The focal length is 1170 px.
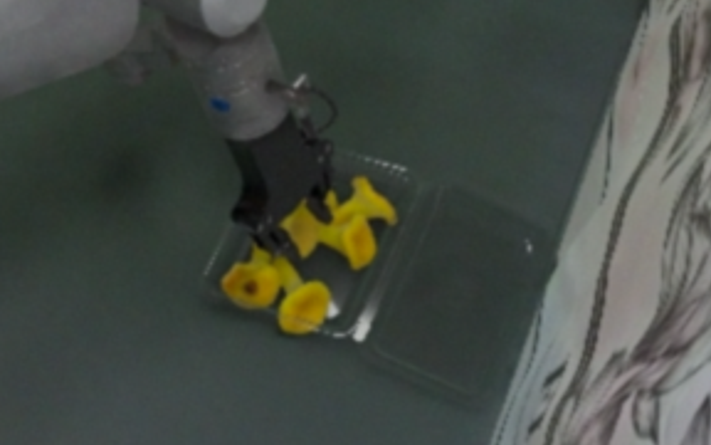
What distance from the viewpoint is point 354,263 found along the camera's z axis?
0.914 m

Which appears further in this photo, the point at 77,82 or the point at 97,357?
the point at 77,82

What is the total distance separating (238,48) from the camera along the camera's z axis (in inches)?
27.92

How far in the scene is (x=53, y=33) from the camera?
584mm

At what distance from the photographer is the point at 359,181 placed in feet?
3.073

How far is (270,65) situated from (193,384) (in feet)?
0.874

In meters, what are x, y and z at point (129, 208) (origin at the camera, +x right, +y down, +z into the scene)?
(-0.183, -0.011, 0.943)

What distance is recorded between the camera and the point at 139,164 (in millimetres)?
963

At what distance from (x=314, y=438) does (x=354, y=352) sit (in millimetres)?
76

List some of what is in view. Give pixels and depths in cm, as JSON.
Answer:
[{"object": "clear plastic box", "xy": [420, 285], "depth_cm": 90.6}]

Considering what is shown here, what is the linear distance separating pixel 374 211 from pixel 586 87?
0.230 meters

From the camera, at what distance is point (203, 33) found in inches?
27.88

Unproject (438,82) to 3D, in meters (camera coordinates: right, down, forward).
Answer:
(0.069, -0.118, 1.025)

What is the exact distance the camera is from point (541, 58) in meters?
1.045

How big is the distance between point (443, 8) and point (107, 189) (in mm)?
340

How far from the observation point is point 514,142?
100.2 centimetres
